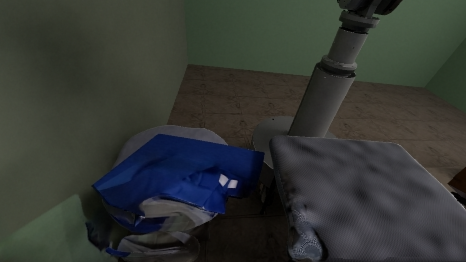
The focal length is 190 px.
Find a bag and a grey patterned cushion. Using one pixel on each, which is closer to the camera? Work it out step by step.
Bag: pixel (186, 214), depth ~ 59.5 cm
Grey patterned cushion: pixel (321, 202), depth ~ 47.2 cm
Depths: 47.2 < 59.5
Closer to the camera: grey patterned cushion
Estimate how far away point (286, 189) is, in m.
0.499
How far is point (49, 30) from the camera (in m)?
0.457
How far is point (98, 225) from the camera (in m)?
0.686
